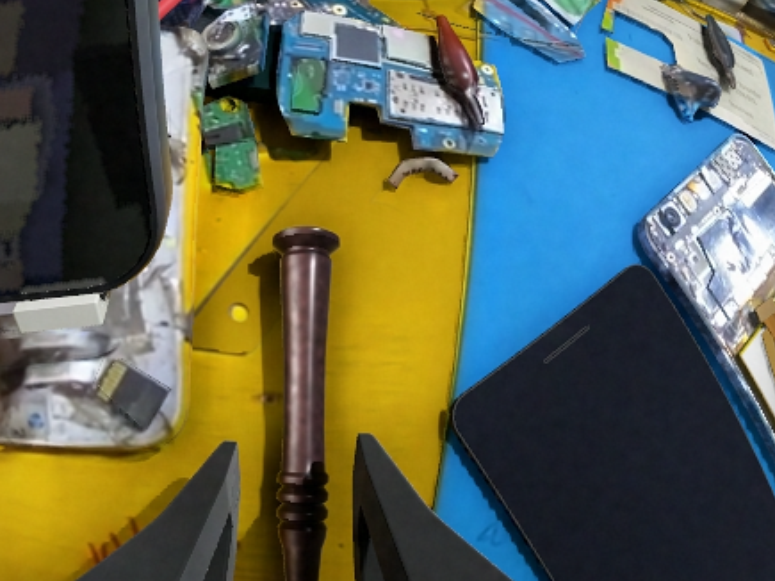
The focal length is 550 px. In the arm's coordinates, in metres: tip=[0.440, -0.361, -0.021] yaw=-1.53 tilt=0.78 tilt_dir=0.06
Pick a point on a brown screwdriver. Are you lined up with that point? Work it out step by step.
Brown screwdriver: pixel (301, 296)
Spot straight below the gripper: (296, 457)
Offset right in the image ≈ -0.001 m
Offset up in the image ≈ 0.036 m
Image right, in the arm's axes = (cos(yaw), sin(yaw)) = (cos(-1.53), sin(-1.53)) = (0.041, -0.999)
Image up, in the arm's axes = (-sin(yaw), cos(yaw)) = (0.999, 0.041)
Move = offset right × image right + offset up × image up = -0.001 × (0.041, -0.999) + 0.036 × (0.999, 0.041) = (0.036, 0.002) m
Target = tip + move = (0.440, -0.361) + (0.036, 0.002) = (0.476, -0.359) m
Length of the move = √(0.036² + 0.002²) = 0.036 m
Lined up (within 0.02 m)? 0.036 ≥ 0.02, so no
